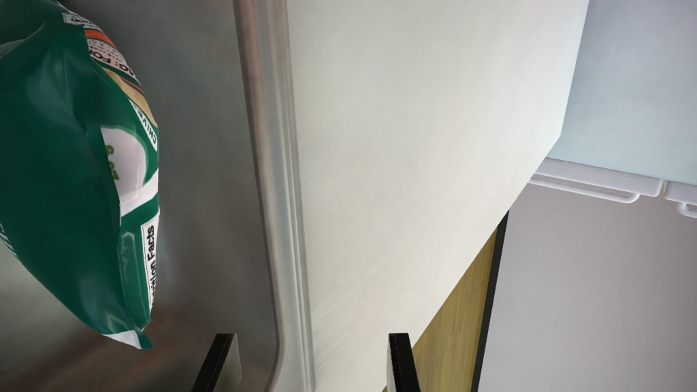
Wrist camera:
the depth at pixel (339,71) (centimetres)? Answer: 25.6 cm
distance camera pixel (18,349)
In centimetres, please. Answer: 25.0 cm
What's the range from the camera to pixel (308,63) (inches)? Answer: 9.1 in
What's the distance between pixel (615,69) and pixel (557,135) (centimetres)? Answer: 21.1 cm
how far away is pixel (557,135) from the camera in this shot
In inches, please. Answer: 45.9 in
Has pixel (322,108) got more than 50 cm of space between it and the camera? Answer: no
